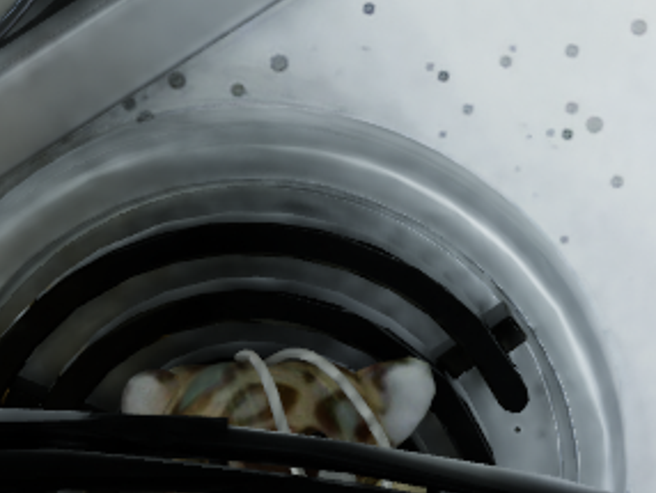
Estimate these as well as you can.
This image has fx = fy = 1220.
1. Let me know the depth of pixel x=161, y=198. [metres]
0.211m
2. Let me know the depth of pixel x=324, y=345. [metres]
0.216m
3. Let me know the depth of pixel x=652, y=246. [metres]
0.217m
